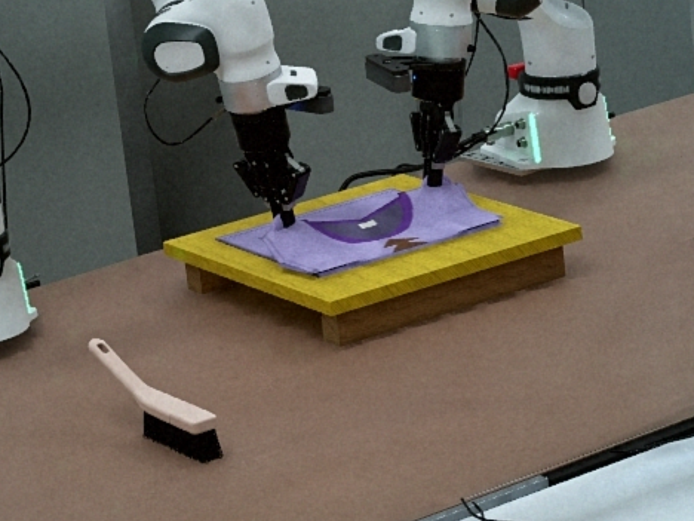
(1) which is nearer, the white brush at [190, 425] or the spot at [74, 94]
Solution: The white brush at [190, 425]
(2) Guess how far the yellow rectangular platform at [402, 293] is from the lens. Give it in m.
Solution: 4.43 metres
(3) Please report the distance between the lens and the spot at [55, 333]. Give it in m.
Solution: 4.62 metres
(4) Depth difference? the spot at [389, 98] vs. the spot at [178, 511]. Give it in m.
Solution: 2.58 metres
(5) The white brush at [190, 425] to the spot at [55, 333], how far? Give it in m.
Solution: 0.64 metres
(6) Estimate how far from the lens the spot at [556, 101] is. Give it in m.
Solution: 5.05 metres
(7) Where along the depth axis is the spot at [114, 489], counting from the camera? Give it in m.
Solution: 3.99 metres
